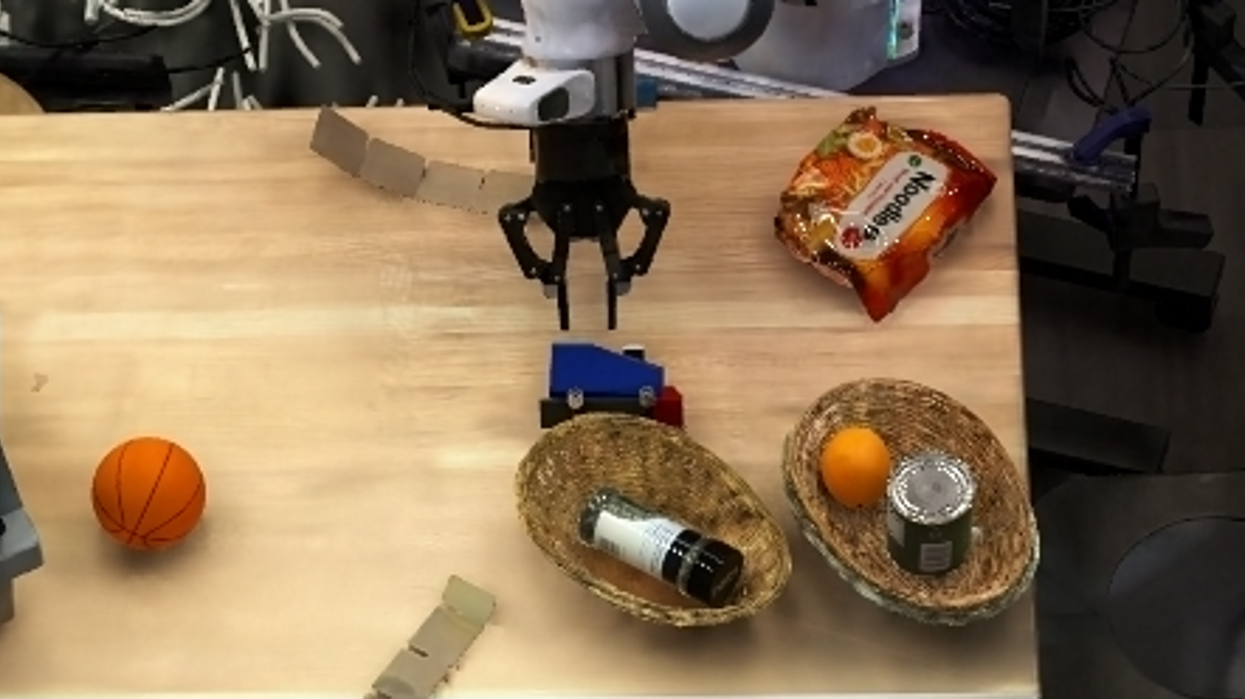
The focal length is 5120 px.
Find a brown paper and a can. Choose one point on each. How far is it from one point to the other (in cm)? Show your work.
Brown paper: pixel (390, 173), depth ≈ 419.3 cm
Can: pixel (939, 534), depth ≈ 387.5 cm
Gap in the image plane ≈ 51.2 cm
Depth gap = 419.3 - 387.5 = 31.8 cm
Distance = √(gap in the image plane² + depth gap²) = √(51.2² + 31.8²) = 60.3 cm
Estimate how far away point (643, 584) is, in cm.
396.8
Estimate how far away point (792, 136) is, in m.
4.20
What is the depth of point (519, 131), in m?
4.22
